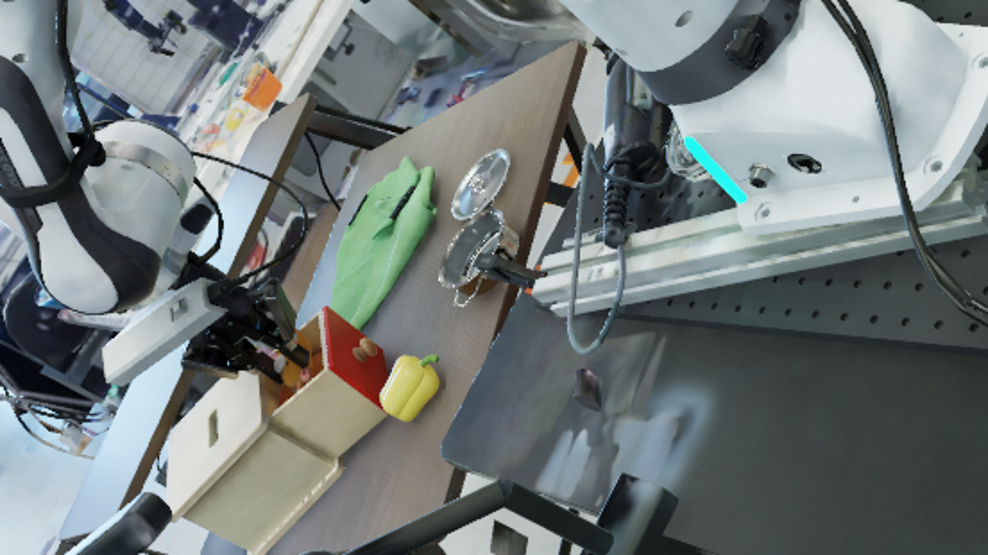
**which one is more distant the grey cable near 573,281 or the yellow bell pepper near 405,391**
yellow bell pepper

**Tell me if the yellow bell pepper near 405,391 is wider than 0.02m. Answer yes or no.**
Yes.

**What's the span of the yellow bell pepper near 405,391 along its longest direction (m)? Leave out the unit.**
0.07

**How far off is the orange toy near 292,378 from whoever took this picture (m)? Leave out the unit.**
1.25

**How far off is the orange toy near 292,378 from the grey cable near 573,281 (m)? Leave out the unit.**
0.46

